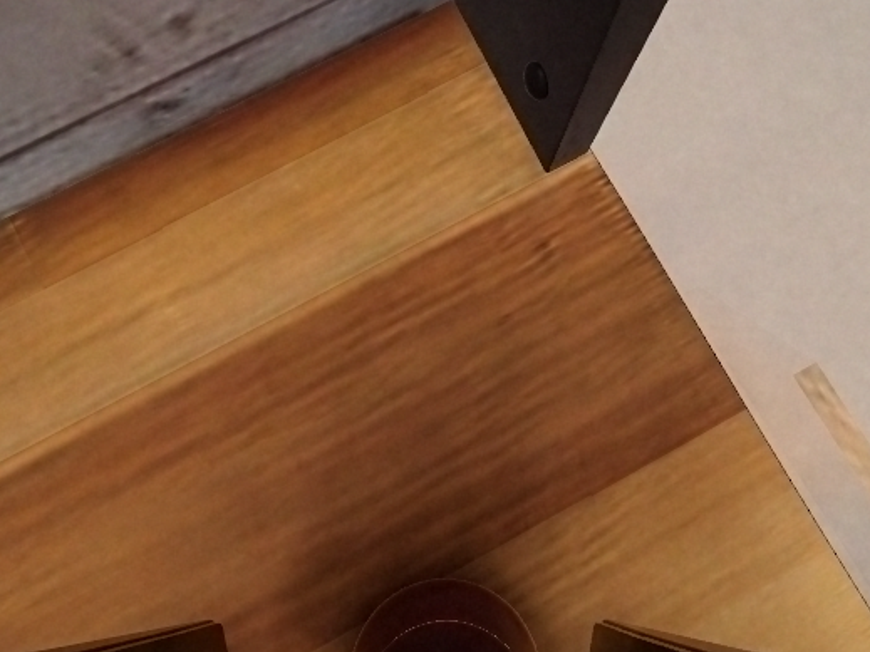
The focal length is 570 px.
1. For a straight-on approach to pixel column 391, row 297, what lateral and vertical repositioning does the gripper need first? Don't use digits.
left by zero centimetres, then up by five centimetres
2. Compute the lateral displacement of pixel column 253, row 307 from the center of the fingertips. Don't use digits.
left by three centimetres
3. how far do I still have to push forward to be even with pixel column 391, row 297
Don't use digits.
five centimetres
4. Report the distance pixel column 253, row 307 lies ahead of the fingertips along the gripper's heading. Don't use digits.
five centimetres
